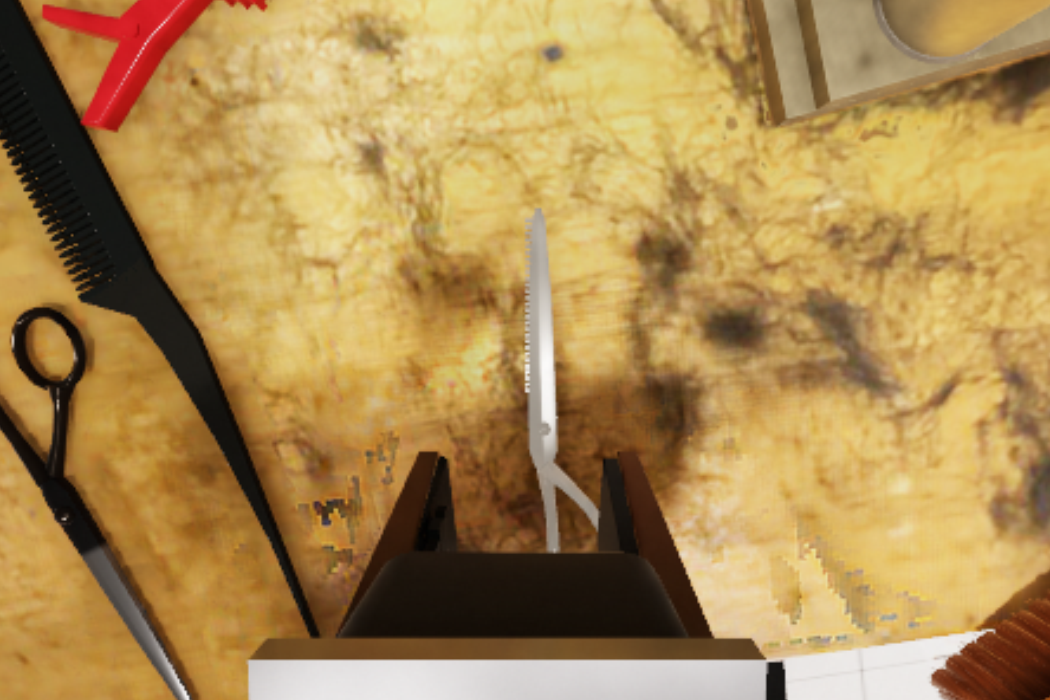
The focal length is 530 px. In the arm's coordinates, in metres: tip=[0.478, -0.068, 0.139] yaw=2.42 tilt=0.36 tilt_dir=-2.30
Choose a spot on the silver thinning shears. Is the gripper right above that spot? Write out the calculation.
Silver thinning shears: at (542, 299)
Spot straight below the gripper: (529, 437)
Gap right in the image ≈ 0.004 m
Gap up in the image ≈ 0.045 m
Image right, in the arm's axes = (cos(yaw), sin(yaw)) = (cos(2.42), sin(2.42)) = (-0.751, 0.661)
Image up, in the arm's axes = (-sin(yaw), cos(yaw)) = (-0.661, -0.751)
Move = gap right × image right + gap up × image up = 0.004 × (-0.751, 0.661) + 0.045 × (-0.661, -0.751) = (-0.033, -0.031) m
New position = tip + move = (0.478, -0.068) + (-0.033, -0.031) = (0.445, -0.099) m
Distance to move = √((-0.033)² + (-0.031)²) = 0.045 m
Lined up (within 0.02 m)? 0.045 ≥ 0.02, so no
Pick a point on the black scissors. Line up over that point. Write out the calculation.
Black scissors: at (72, 504)
Spot straight below the gripper: (529, 437)
Gap right in the image ≈ -0.152 m
Gap up in the image ≈ -0.023 m
Image right, in the arm's axes = (cos(yaw), sin(yaw)) = (cos(2.42), sin(2.42)) = (-0.751, 0.661)
Image up, in the arm's axes = (-sin(yaw), cos(yaw)) = (-0.661, -0.751)
Move = gap right × image right + gap up × image up = -0.152 × (-0.751, 0.661) + (-0.023) × (-0.661, -0.751) = (0.129, -0.083) m
New position = tip + move = (0.478, -0.068) + (0.129, -0.083) = (0.607, -0.151) m
Distance to move = √(0.129² + (-0.083)²) = 0.153 m
Lined up already (within 0.02 m)? 0.153 ≥ 0.02, so no
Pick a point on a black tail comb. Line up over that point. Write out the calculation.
Black tail comb: at (17, 74)
Spot straight below the gripper: (529, 437)
Gap right in the image ≈ -0.152 m
Gap up in the image ≈ 0.111 m
Image right, in the arm's axes = (cos(yaw), sin(yaw)) = (cos(2.42), sin(2.42)) = (-0.751, 0.661)
Image up, in the arm's axes = (-sin(yaw), cos(yaw)) = (-0.661, -0.751)
Move = gap right × image right + gap up × image up = -0.152 × (-0.751, 0.661) + 0.111 × (-0.661, -0.751) = (0.041, -0.184) m
New position = tip + move = (0.478, -0.068) + (0.041, -0.184) = (0.519, -0.252) m
Distance to move = √(0.041² + (-0.184)²) = 0.189 m
Lined up already (within 0.02 m)? 0.189 ≥ 0.02, so no
